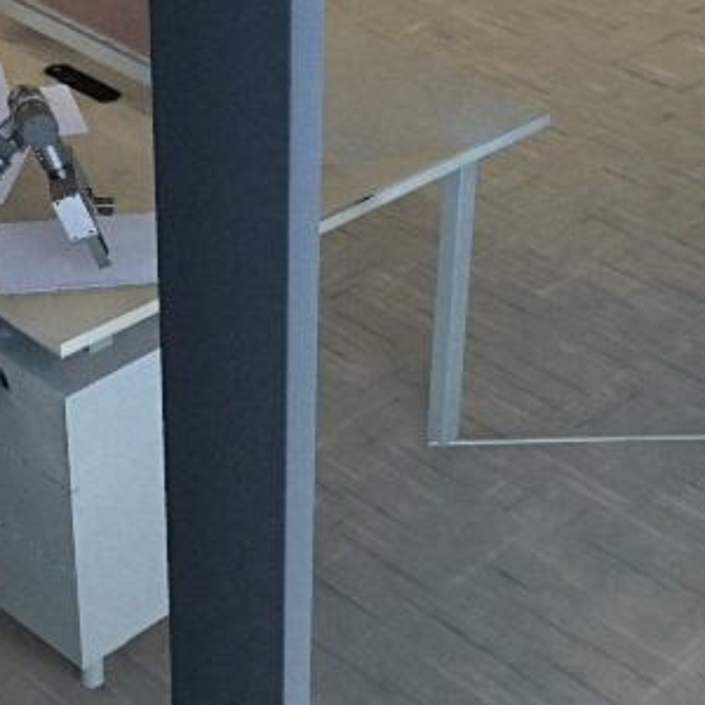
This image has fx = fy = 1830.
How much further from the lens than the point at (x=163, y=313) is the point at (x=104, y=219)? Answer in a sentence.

With the point at (x=163, y=313) set to zero depth, the point at (x=104, y=219) sits at 188 centimeters.

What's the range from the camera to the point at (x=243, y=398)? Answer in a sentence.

Looking through the camera, the point at (x=243, y=398) is about 129 centimeters away.

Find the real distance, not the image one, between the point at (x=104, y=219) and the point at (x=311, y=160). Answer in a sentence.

The vector from the point at (x=104, y=219) to the point at (x=311, y=160) has a length of 190 centimeters.

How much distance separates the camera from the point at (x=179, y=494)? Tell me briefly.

The point at (x=179, y=494) is at a depth of 135 centimeters.

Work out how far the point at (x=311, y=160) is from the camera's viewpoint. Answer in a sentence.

The point at (x=311, y=160) lies at roughly 129 centimeters from the camera.

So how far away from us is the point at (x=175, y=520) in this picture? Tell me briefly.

The point at (x=175, y=520) sits 136 centimeters from the camera.

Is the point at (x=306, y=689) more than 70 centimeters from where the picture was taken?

Yes

